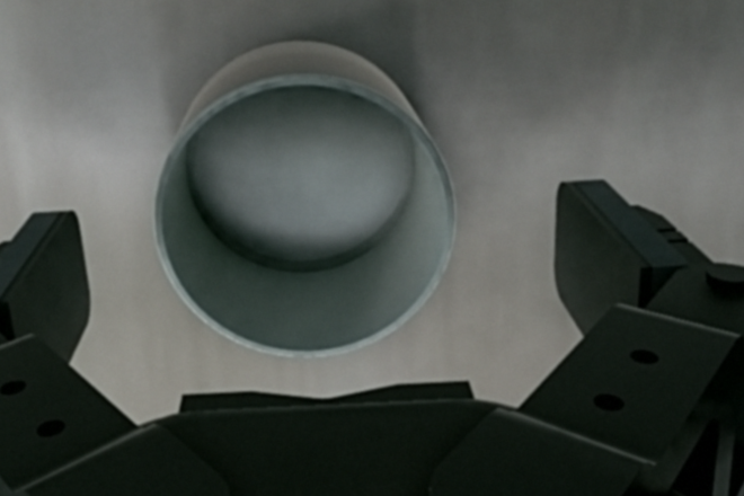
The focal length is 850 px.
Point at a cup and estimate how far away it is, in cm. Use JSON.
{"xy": [281, 189], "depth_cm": 20.1}
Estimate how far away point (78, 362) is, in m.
0.22
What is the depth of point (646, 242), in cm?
11.8
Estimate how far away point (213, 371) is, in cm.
22.2
